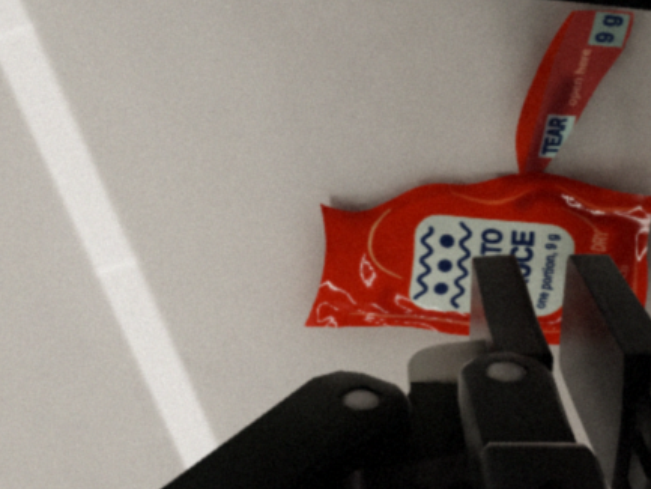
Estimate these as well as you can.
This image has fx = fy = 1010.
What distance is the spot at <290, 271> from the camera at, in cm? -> Approx. 21.3 centimeters.
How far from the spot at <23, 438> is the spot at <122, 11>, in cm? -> Approx. 10.1 centimeters.
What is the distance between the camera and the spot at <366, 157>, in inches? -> Approx. 8.0 inches.
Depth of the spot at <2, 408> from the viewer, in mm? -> Approx. 229 millimeters.
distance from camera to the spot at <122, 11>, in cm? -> Approx. 19.5 centimeters.
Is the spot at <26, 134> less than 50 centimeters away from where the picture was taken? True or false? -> True.
